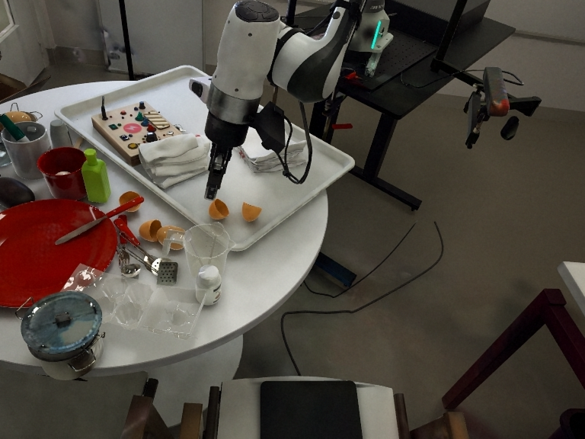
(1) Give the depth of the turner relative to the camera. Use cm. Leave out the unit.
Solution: 80.2
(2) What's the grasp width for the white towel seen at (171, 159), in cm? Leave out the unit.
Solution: 10.5
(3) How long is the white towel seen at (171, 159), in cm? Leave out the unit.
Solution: 15.0
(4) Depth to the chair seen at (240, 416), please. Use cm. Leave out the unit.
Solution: 95.7
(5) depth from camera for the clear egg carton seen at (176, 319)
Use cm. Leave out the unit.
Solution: 71.8
